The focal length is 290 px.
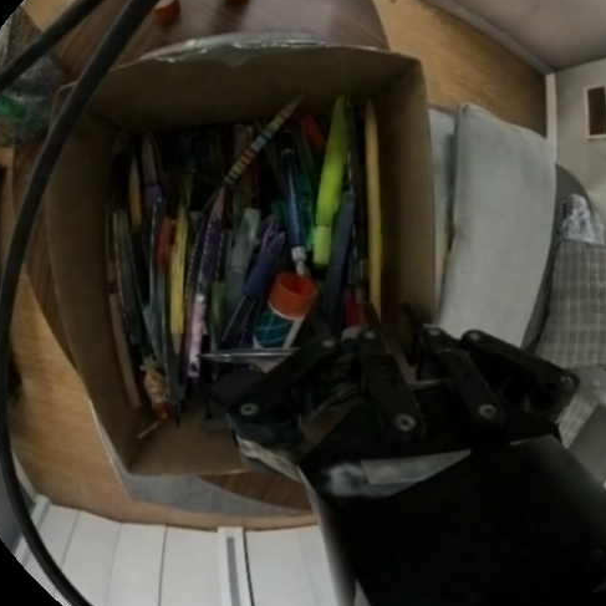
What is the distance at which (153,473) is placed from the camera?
150 mm

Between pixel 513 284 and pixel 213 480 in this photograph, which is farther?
pixel 513 284

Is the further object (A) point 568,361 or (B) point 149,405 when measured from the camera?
(A) point 568,361

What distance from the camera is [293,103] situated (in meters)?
0.157

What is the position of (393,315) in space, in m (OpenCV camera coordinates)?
(0.064, 0.009, 0.199)

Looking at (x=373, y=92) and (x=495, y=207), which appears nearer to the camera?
(x=373, y=92)

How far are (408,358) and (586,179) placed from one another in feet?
6.194

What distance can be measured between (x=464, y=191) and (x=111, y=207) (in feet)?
1.872

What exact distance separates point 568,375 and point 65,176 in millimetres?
254

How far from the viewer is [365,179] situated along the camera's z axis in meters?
0.176

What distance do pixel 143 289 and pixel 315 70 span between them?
0.552 ft

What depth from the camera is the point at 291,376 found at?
10.1cm

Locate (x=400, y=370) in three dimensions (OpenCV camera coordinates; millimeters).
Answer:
(32, 23, 93)

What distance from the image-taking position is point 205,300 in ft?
0.585

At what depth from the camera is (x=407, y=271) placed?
0.171 m

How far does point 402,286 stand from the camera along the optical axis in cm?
18.0

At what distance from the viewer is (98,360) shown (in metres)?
0.147
